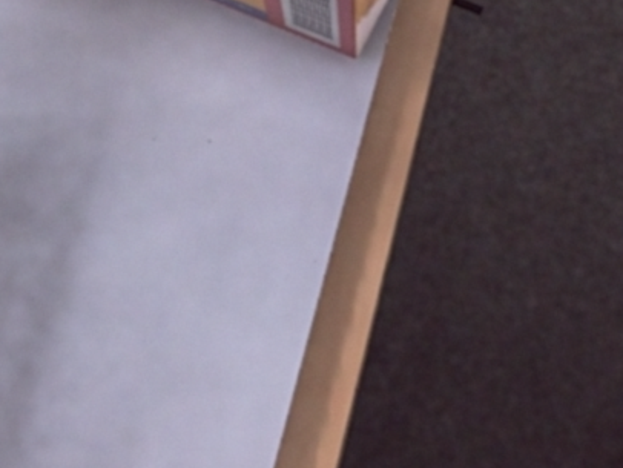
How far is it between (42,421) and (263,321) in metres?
0.082

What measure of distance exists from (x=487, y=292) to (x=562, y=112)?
24.1 centimetres

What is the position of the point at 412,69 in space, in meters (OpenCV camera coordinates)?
(0.042, -0.069, 0.350)

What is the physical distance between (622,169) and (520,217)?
0.135 m

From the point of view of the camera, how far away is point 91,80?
1.102 feet

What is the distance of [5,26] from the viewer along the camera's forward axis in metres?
0.345

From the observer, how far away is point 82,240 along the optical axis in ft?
1.044

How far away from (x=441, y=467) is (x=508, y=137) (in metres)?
0.384

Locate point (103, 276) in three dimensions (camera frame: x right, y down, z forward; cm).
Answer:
(-7.5, 1.5, 31.4)

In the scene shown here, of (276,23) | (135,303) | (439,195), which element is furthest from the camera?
(439,195)

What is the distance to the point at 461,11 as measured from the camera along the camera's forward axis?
1055 mm

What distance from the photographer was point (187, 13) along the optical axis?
1.121ft

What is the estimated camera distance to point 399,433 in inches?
36.38

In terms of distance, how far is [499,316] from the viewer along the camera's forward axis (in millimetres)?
950

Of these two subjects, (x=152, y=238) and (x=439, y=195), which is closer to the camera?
(x=152, y=238)

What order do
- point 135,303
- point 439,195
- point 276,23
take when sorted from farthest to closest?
1. point 439,195
2. point 276,23
3. point 135,303

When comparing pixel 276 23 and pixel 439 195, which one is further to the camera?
pixel 439 195

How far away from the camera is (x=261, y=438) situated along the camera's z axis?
29.5 cm

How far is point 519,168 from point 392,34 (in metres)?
0.673

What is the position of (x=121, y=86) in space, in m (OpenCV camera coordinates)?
(-0.074, -0.058, 0.334)

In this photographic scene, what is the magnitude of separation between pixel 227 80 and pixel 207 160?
3.4cm

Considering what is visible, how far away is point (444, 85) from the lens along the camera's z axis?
1029mm
